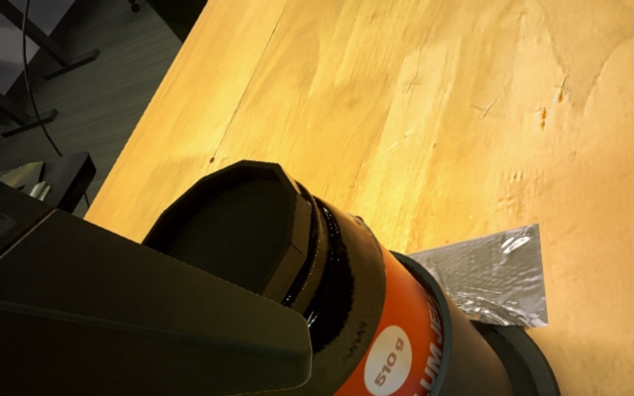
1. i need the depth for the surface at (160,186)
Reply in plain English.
The surface at (160,186) is at a depth of 48.3 centimetres.
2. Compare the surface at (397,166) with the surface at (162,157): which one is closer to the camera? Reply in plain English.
Of the surface at (397,166) and the surface at (162,157), nearest the camera position is the surface at (397,166).
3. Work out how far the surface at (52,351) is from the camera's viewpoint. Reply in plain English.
Judging by eye, the surface at (52,351) is 5.7 centimetres from the camera.
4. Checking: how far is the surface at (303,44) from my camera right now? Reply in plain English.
Seen from the camera, the surface at (303,44) lies at a depth of 48.9 centimetres.
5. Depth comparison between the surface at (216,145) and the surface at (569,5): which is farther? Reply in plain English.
Given the surface at (216,145) and the surface at (569,5), the farther one from the lens is the surface at (216,145).
